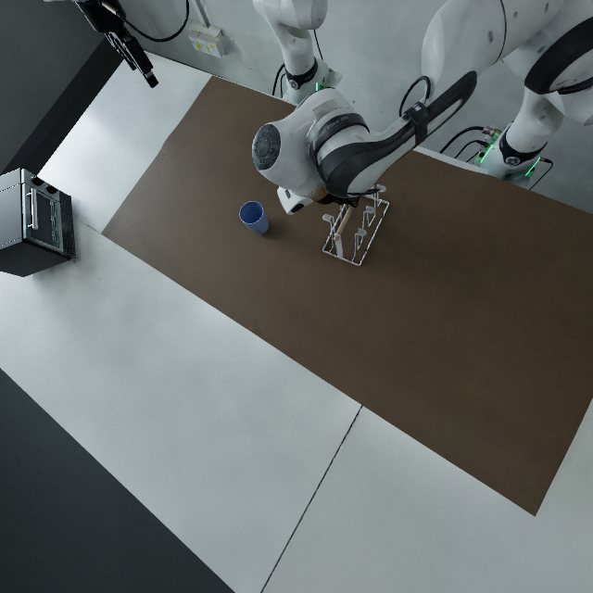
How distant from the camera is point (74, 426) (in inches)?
38.05

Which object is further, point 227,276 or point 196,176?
point 196,176

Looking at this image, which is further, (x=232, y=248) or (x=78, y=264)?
(x=78, y=264)

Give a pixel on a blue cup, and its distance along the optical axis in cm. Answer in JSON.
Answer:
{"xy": [258, 224], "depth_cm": 91.1}

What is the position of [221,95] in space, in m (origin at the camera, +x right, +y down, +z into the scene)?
(-0.299, -0.803, 1.161)

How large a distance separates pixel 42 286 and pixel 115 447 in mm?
683

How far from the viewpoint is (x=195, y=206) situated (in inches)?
42.13

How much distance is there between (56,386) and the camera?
39.80 inches

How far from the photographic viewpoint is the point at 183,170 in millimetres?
1115

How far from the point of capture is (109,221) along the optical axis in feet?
3.69

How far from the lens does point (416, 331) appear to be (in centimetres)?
83.8

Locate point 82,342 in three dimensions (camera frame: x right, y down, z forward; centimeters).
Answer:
(-76.0, 16.3, 103.1)

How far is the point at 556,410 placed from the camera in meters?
0.74

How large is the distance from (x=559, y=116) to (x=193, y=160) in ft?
3.79

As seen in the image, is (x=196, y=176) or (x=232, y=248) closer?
(x=232, y=248)

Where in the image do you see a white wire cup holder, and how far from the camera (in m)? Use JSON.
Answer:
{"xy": [345, 220], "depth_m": 0.761}

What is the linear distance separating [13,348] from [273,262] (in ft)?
3.38

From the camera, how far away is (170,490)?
866 millimetres

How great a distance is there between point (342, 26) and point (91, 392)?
73.33 inches
